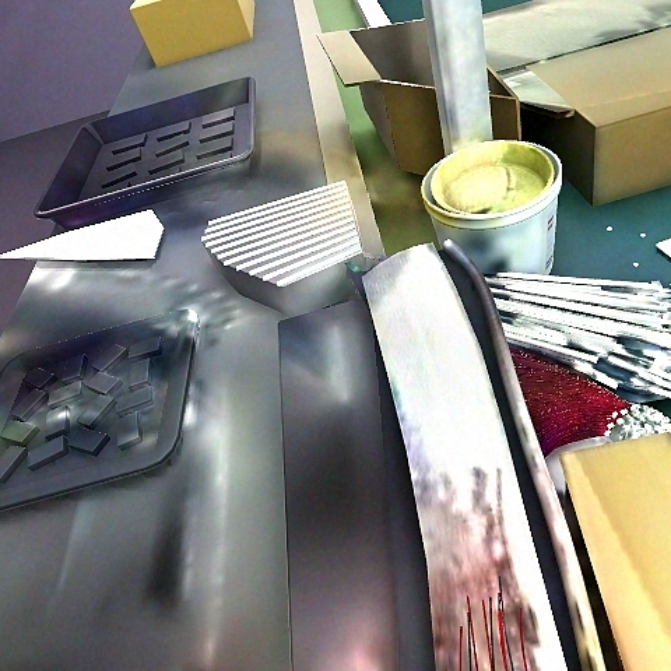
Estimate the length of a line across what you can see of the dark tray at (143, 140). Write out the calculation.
Physical size: about 34.4 cm
Opposite edges: (48, 183), (255, 123)
Size in pixels = sqrt((255 - 48)^2 + (183 - 123)^2) = 216 px
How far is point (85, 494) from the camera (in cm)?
49.3
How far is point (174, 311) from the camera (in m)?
0.631
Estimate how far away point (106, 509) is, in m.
0.476
